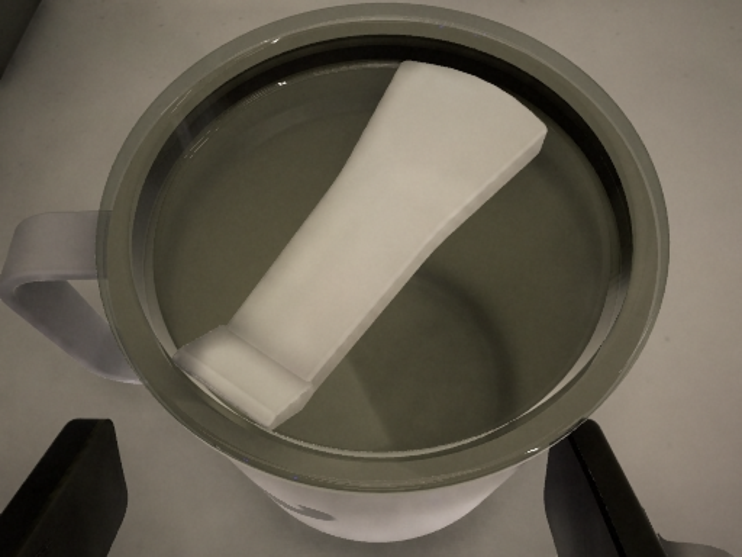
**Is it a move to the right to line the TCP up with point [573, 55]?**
Yes

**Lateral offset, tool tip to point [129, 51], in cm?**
9 cm left

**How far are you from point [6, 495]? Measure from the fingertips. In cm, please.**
12 cm

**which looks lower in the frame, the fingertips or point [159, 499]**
Point [159, 499]

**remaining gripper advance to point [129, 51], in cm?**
17 cm

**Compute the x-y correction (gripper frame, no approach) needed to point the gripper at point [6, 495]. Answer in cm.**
10 cm left, 5 cm down

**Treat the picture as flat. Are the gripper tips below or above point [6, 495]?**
Above

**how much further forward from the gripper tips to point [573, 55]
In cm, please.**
17 cm

